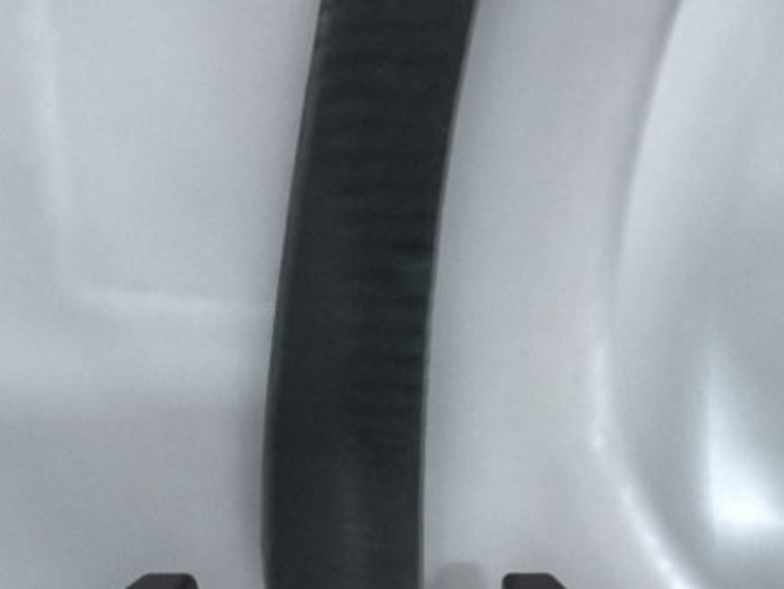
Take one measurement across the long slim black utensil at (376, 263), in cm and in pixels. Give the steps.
Actual size ≈ 1.4 cm
Endpoints: (282, 252), (437, 271)
Apparent size = sqrt((437 - 282)^2 + (271 - 252)^2) = 156 px
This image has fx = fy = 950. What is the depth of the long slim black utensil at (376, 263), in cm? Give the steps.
Distance = focal length * actual size / apparent size = 950 * 1.4 / 156 = 8.5 cm
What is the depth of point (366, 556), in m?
0.094
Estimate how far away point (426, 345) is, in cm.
8.8
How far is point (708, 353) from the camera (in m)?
0.138
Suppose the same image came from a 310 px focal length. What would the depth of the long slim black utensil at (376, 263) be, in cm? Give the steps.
Distance = focal length * actual size / apparent size = 310 * 1.4 / 156 = 2.8 cm
